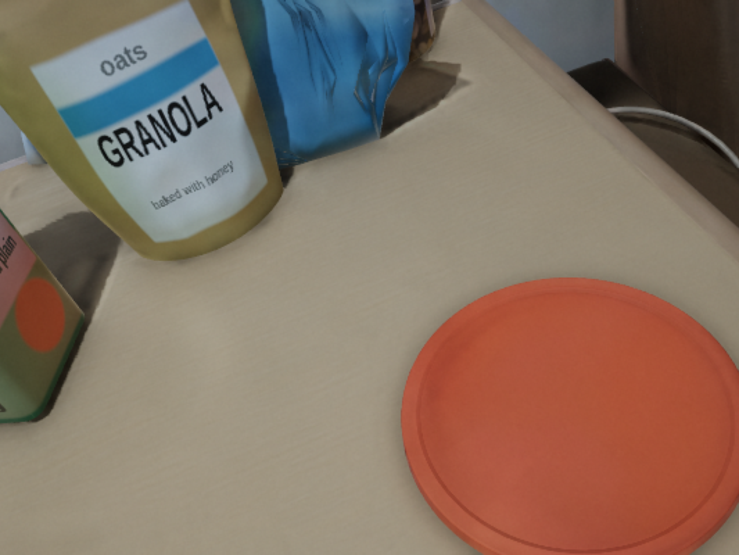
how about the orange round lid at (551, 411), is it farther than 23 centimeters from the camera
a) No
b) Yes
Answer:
b
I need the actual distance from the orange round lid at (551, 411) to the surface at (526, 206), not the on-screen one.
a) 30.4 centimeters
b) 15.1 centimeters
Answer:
b
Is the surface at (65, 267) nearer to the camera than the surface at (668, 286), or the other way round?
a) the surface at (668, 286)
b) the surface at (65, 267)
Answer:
a
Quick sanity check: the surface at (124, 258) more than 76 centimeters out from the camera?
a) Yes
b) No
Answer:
b
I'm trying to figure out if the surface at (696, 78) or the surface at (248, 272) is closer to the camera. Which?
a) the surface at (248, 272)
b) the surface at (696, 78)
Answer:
a
